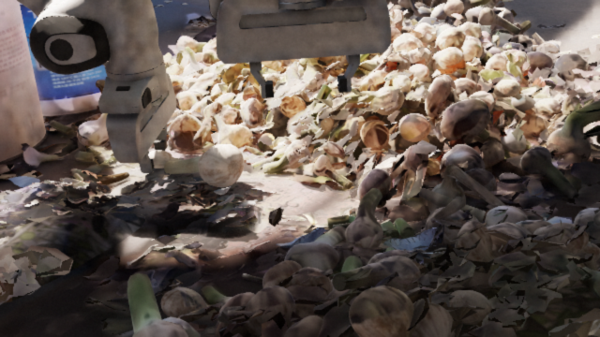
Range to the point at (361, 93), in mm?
1016 mm
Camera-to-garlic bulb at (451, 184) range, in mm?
852 mm
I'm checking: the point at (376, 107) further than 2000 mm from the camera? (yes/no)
no
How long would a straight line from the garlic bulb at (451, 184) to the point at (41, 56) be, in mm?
591 mm
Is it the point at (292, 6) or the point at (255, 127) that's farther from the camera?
the point at (255, 127)
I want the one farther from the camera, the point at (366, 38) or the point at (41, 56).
the point at (41, 56)
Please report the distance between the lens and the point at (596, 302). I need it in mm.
560 mm
